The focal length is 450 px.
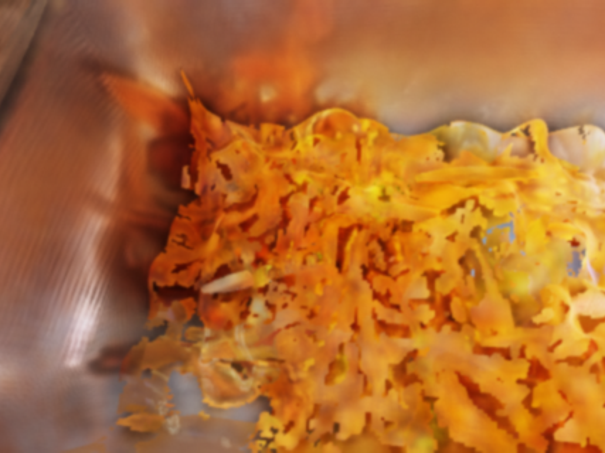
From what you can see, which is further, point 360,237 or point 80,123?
point 360,237

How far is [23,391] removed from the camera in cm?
17.5

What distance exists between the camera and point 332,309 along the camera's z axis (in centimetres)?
24.8

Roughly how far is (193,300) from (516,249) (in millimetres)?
192

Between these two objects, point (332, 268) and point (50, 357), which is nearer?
point (50, 357)

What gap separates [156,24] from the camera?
246 mm

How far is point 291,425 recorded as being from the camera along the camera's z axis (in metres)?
0.24

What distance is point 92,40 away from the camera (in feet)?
0.70

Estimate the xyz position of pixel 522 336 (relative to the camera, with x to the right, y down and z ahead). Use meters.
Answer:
(0.113, 0.057, 0.239)

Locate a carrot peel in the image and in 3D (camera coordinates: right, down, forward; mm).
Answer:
(414, 215), at (66, -6, 271)

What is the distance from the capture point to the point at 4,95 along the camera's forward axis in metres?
0.16

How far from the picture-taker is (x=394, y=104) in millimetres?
299

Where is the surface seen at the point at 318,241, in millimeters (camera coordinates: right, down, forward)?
(9, 8, 256)

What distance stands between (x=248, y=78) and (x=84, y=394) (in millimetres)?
205

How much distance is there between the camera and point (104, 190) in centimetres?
22.9

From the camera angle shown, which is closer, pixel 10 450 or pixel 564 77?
pixel 10 450

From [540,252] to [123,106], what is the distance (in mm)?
250

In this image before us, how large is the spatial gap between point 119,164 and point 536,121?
0.810ft
